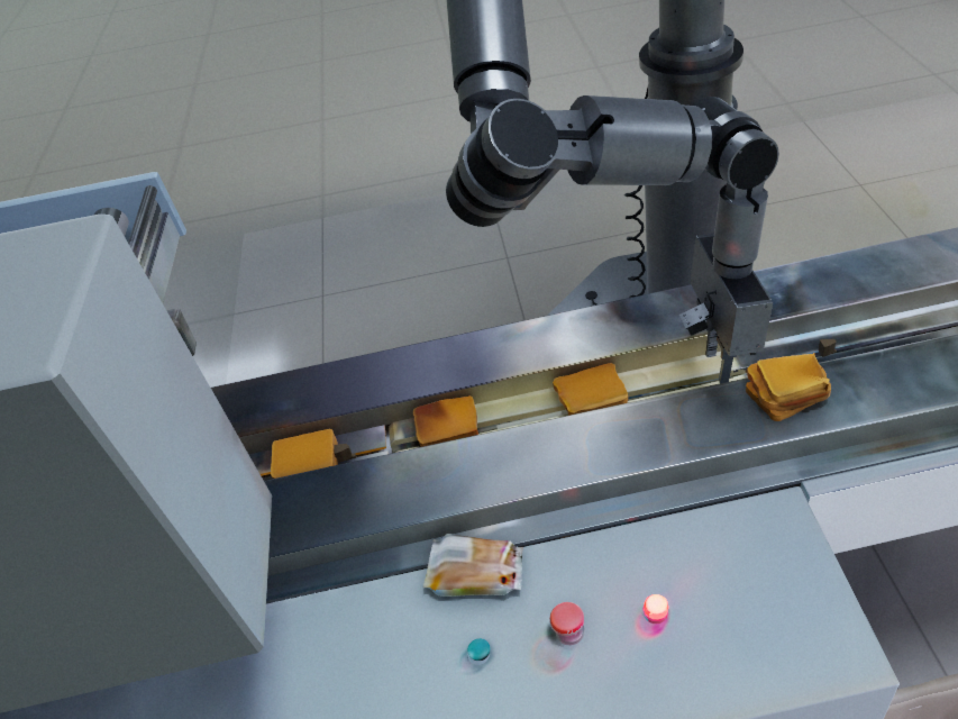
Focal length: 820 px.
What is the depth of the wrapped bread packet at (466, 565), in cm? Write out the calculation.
Real size ≈ 11.3 cm
Endpoints: (428, 564), (522, 567)
Size in pixels = √((522 - 428)² + (567 - 564)²) = 94 px
Depth = focal length × real size / size in pixels = 820 × 11.3 / 94 = 98.6 cm
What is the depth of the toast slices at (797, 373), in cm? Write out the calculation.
Real size ≈ 7.7 cm
Endpoints: (763, 382), (821, 368)
Size in pixels = √((821 - 763)² + (382 - 368)²) = 60 px
Depth = focal length × real size / size in pixels = 820 × 7.7 / 60 = 105.2 cm
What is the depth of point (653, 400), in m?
1.100
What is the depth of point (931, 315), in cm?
120.8
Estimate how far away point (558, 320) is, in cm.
123.5
